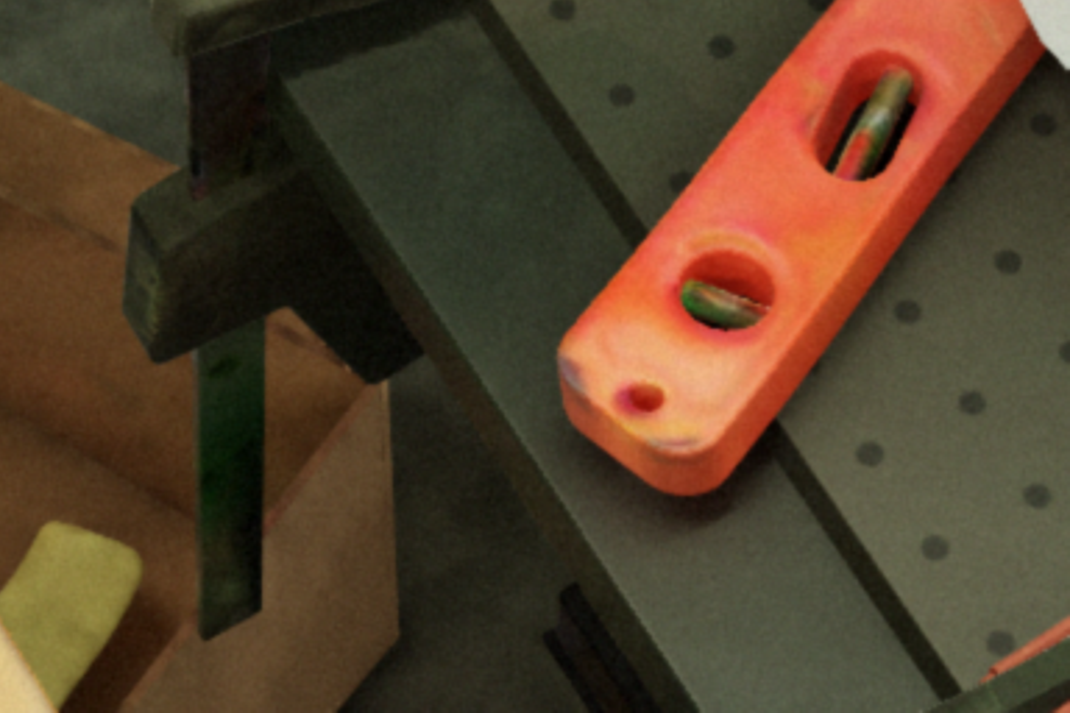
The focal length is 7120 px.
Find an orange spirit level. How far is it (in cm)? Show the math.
Position in the image: (951, 26)
Opposite edges: (740, 119), (896, 245)
Span in the image = sqrt((896 - 740)^2 + (245 - 119)^2) = 201 px
Physical span ≈ 4.3 cm
Distance from the camera = focal length * physical span / span in the image = 7120 * 4.3 / 201 = 152.3 cm
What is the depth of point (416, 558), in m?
2.374
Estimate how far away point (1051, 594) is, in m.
1.478
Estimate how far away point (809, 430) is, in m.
1.501
